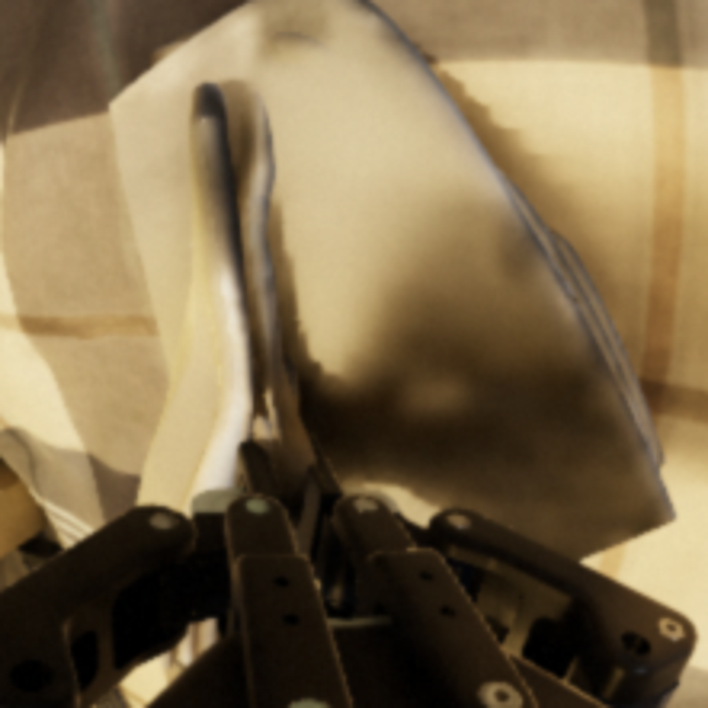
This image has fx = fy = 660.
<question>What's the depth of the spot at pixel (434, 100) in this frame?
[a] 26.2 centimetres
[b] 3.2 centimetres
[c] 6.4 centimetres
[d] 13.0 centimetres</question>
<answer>d</answer>
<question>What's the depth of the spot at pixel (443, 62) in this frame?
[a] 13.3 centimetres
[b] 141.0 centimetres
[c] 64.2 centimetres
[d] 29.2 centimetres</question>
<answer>a</answer>
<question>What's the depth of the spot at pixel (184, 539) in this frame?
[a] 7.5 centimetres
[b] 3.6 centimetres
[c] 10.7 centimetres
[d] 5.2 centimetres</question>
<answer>c</answer>
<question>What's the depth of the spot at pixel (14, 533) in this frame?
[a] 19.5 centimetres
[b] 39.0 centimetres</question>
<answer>b</answer>
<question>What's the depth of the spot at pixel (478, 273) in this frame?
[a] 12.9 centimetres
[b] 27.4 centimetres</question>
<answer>a</answer>
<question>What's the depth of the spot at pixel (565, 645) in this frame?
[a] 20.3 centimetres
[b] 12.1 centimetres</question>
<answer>b</answer>
